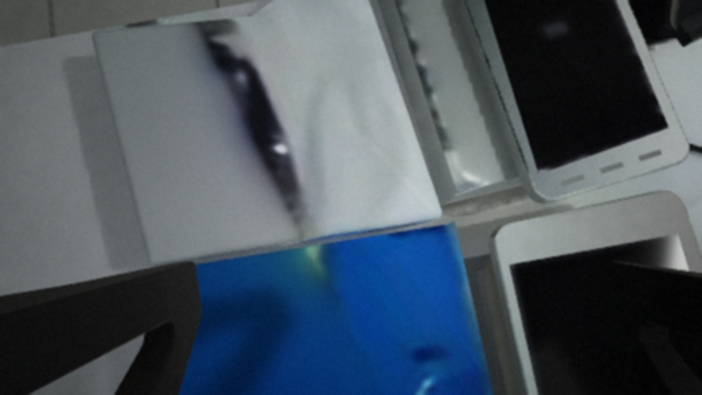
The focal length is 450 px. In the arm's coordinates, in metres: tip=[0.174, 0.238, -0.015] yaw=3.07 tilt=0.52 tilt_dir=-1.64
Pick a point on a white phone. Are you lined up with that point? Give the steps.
White phone: at (620, 121)
Spot straight below the gripper: (377, 284)
Gap right in the image ~ 0.101 m
Gap up in the image ~ 0.066 m
Image right, in the arm's axes = (cos(yaw), sin(yaw)) = (cos(3.07), sin(3.07)) = (-0.997, 0.072)
Image up, in the arm's axes = (-sin(yaw), cos(yaw)) = (-0.072, -0.997)
Move = gap right * image right + gap up * image up = 0.101 * (-0.997, 0.072) + 0.066 * (-0.072, -0.997) = (-0.105, -0.059) m
Goal = tip + move = (0.174, 0.238) + (-0.105, -0.059) = (0.069, 0.179) m
Length of the move = sqrt((-0.105)**2 + (-0.059)**2) = 0.120 m
Lined up (within 0.02 m)? 0.120 >= 0.02, so no
